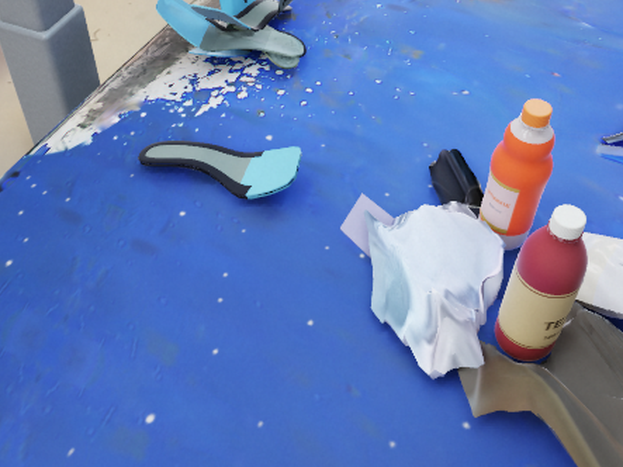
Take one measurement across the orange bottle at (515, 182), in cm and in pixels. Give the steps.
Real span ≈ 6.2 cm
Edges: (489, 174), (542, 191)
Span in the image = √((542 − 489)² + (191 − 174)²) = 56 px
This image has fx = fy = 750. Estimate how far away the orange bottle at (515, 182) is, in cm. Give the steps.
Depth = focal length × real span / span in the image = 750 × 6.2 / 56 = 83.0 cm
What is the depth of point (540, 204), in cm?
99.2
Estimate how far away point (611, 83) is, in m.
1.174
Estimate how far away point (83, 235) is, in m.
0.948
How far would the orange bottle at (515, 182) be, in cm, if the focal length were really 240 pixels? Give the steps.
Depth = focal length × real span / span in the image = 240 × 6.2 / 56 = 26.6 cm
